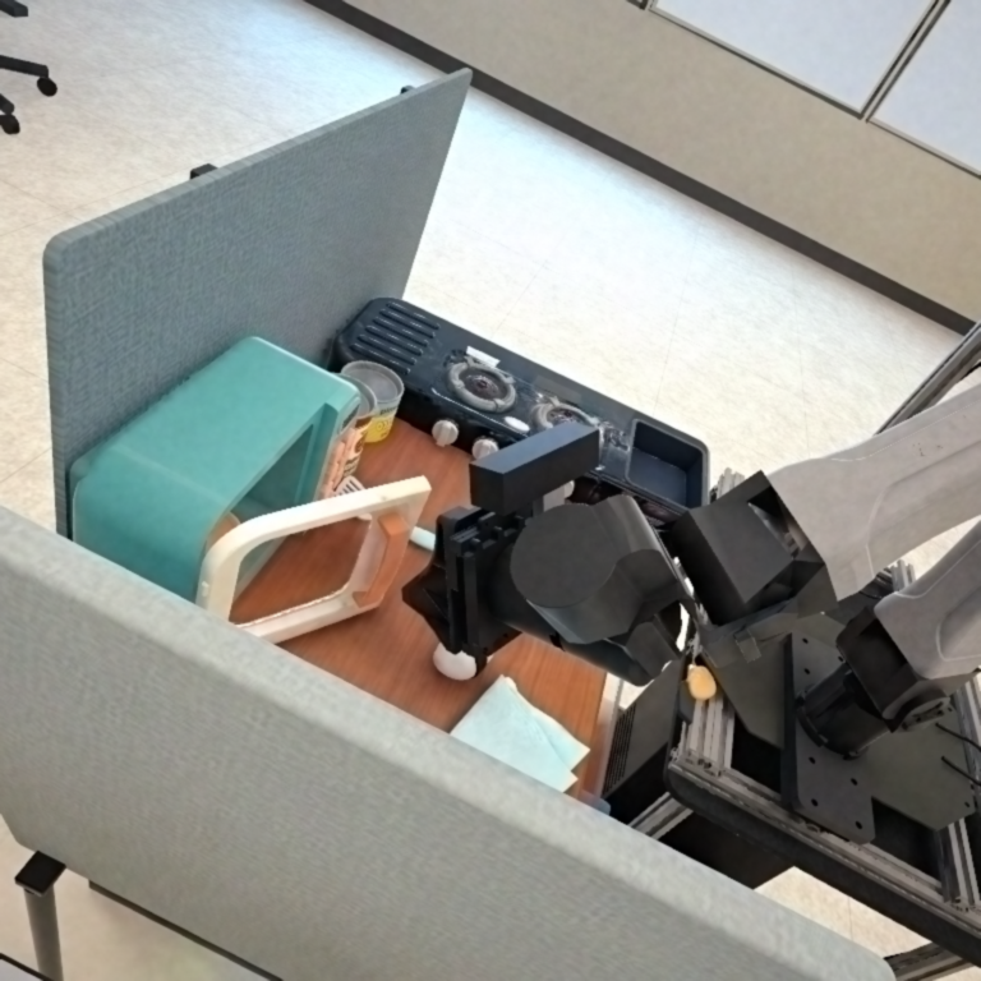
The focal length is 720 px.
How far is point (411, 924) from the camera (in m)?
0.416
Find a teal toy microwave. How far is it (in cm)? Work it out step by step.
Location: (193, 468)
Edge pixels: (129, 420), (401, 559)
Size in the image = √((401 - 129)² + (559 - 420)²) = 305 px
Actual size ≈ 20.2 cm
Depth = focal length · actual size / size in the image = 720 · 20.2 / 305 = 47.7 cm
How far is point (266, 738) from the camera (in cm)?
34.6
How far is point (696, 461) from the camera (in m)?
0.907
